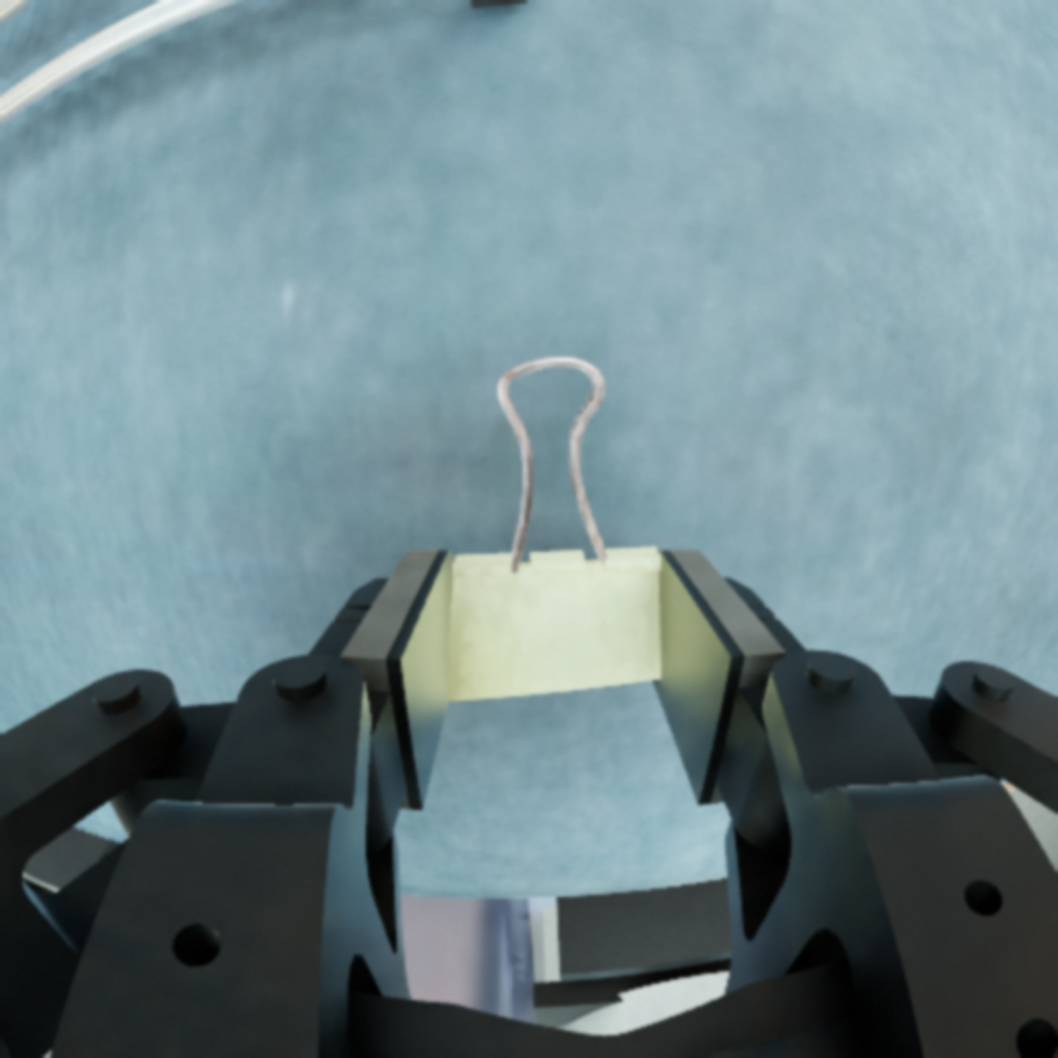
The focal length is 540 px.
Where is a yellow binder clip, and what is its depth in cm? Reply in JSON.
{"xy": [496, 656], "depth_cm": 8.4}
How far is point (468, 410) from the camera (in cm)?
13.8
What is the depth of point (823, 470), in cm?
14.3
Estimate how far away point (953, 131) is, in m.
0.106
